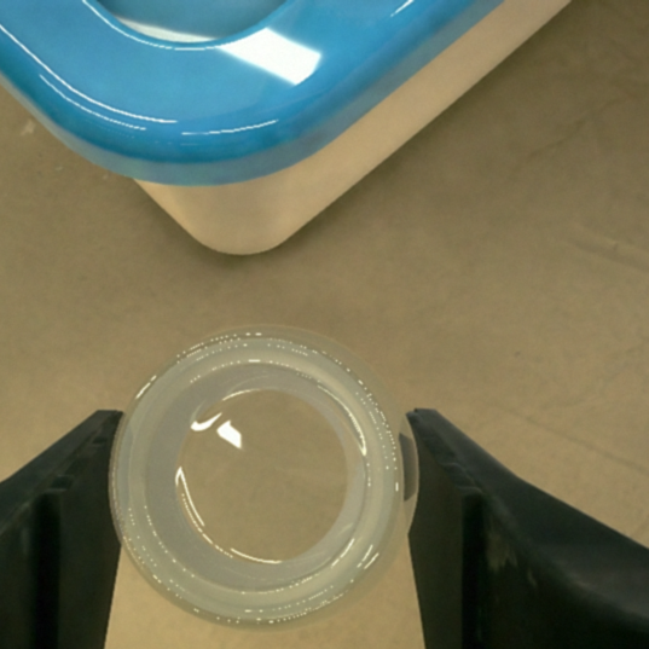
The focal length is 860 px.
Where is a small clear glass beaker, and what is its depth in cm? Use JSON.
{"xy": [233, 479], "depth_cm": 16.9}
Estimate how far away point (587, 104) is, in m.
0.36
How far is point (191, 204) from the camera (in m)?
0.28
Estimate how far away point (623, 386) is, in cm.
33.9
